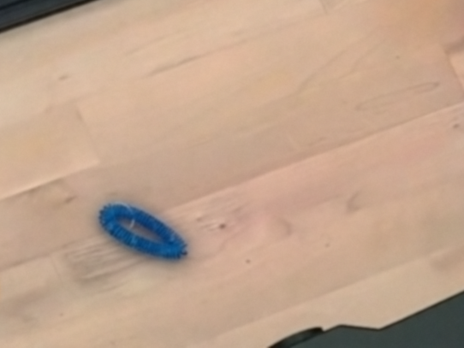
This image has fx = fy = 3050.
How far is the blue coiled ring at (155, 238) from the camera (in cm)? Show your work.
Physical size ≈ 6.6 cm
Edges: (100, 209), (185, 255)
Size in pixels = √((185 − 100)² + (255 − 209)²) = 97 px
Distance = focal length × physical size / size in pixels = 3050 × 6.6 / 97 = 207.5 cm
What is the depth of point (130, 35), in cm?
213.8
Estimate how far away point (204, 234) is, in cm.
209.2
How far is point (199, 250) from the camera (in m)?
2.087
